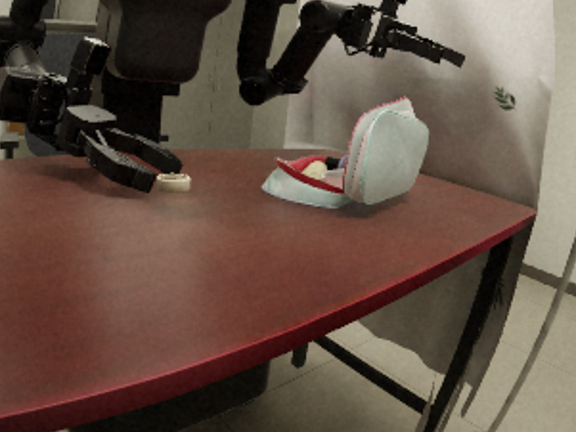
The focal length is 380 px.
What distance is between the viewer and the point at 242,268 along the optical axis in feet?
0.95

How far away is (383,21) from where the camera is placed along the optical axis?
2.059ft

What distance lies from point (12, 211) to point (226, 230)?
240 millimetres

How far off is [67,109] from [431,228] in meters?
0.51

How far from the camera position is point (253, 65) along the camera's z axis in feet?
2.86

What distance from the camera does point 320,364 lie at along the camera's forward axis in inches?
50.14

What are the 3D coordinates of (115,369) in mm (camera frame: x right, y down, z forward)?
(-84, 76, 162)

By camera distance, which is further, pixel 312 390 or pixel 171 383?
pixel 312 390

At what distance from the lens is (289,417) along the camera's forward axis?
1.01 metres

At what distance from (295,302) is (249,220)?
166 millimetres

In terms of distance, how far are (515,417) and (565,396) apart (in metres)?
0.31

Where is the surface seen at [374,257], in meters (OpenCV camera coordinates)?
(0.080, 0.038, 0.342)

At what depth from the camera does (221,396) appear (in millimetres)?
860

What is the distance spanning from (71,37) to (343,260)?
64.52 inches

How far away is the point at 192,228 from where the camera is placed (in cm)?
35.8

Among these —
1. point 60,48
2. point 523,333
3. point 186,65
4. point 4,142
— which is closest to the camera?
point 186,65

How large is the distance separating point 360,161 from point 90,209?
30.8 centimetres

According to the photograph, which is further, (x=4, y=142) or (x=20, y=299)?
(x=4, y=142)

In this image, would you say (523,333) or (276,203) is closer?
(276,203)

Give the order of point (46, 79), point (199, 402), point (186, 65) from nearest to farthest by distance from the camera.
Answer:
point (46, 79)
point (186, 65)
point (199, 402)

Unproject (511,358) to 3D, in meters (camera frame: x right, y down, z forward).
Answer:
(0.953, 0.610, 1.337)

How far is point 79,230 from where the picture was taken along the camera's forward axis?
1.032 feet

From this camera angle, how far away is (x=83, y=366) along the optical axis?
0.16m
